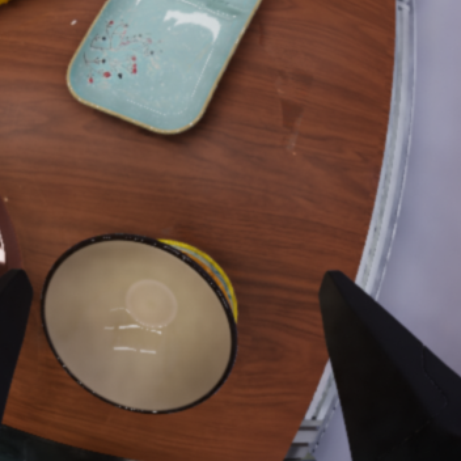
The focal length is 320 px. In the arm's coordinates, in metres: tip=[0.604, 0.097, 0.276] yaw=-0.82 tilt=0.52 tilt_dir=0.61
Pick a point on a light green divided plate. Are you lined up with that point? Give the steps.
Light green divided plate: pixel (142, 60)
Going straight down, the gripper lands at: (175, 224)
Offset right in the image ~ -0.032 m
Offset up in the image ~ 0.157 m
Image right, in the arm's axes = (cos(yaw), sin(yaw)) = (cos(-0.82), sin(-0.82)) = (0.682, -0.731)
Image up, in the arm's axes = (-sin(yaw), cos(yaw)) = (0.731, 0.682)
Move = offset right * image right + offset up * image up = -0.032 * (0.682, -0.731) + 0.157 * (0.731, 0.682) = (0.093, 0.130) m
Target = tip + move = (0.604, 0.097) + (0.093, 0.130) = (0.697, 0.227) m
Length of the move = sqrt(0.093**2 + 0.130**2) = 0.160 m
Lined up (within 0.02 m)? 0.160 >= 0.02, so no
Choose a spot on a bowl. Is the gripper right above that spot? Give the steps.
Bowl: pixel (160, 313)
Going straight down, the gripper lands at: (175, 224)
Offset right in the image ~ -0.011 m
Offset up in the image ~ -0.061 m
Image right, in the arm's axes = (cos(yaw), sin(yaw)) = (cos(-0.82), sin(-0.82)) = (0.682, -0.731)
Image up, in the arm's axes = (-sin(yaw), cos(yaw)) = (0.731, 0.682)
Move = offset right * image right + offset up * image up = -0.011 * (0.682, -0.731) + (-0.061) * (0.731, 0.682) = (-0.052, -0.034) m
Target = tip + move = (0.604, 0.097) + (-0.052, -0.034) = (0.552, 0.063) m
Length of the move = sqrt((-0.052)**2 + (-0.034)**2) = 0.062 m
Lined up (within 0.02 m)? 0.062 >= 0.02, so no
